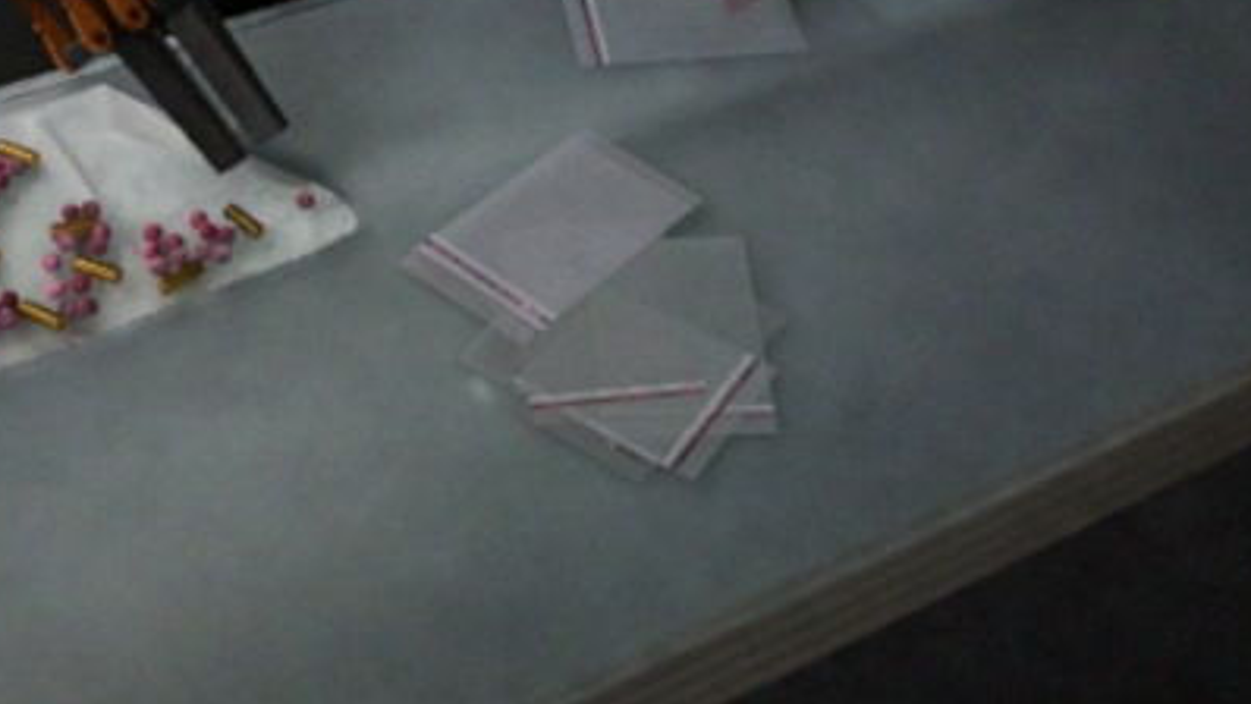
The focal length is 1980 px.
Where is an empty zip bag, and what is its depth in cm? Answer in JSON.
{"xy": [579, 224], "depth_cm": 82.5}
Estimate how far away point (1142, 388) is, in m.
0.788
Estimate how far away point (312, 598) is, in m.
0.693
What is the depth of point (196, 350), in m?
0.772
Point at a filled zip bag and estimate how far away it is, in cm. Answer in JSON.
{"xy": [674, 11], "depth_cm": 93.5}
